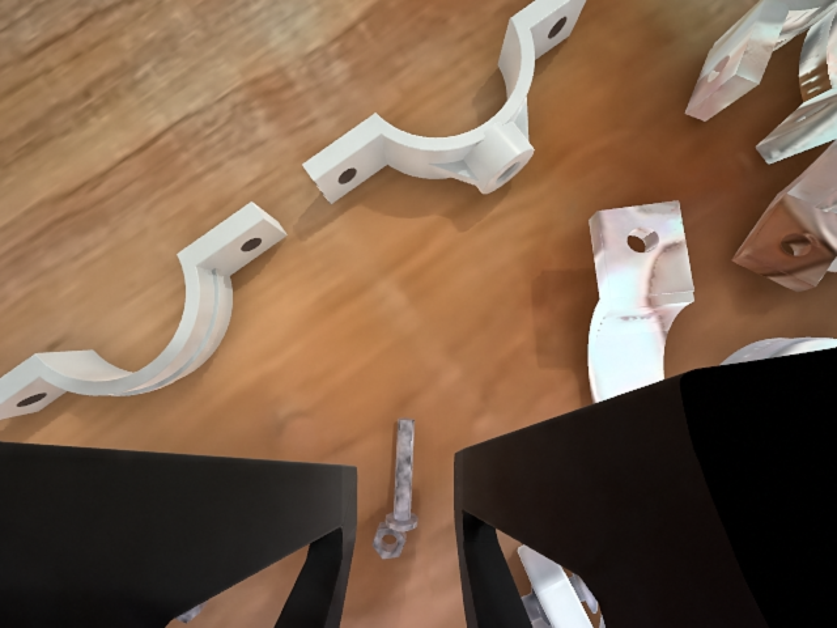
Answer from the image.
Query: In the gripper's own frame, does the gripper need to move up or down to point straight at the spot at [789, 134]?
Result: Up
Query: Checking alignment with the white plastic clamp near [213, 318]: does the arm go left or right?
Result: Left
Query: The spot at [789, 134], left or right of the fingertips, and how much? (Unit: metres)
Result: Right 0.099 m
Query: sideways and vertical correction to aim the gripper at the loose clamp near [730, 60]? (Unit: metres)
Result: Right 0.082 m and up 0.104 m
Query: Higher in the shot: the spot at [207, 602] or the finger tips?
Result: The finger tips
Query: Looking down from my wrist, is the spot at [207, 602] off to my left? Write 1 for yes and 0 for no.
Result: 1
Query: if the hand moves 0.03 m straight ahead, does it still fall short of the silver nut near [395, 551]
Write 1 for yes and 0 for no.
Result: 0
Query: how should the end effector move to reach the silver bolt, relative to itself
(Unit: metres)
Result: Left 0.001 m, down 0.011 m and forward 0.015 m
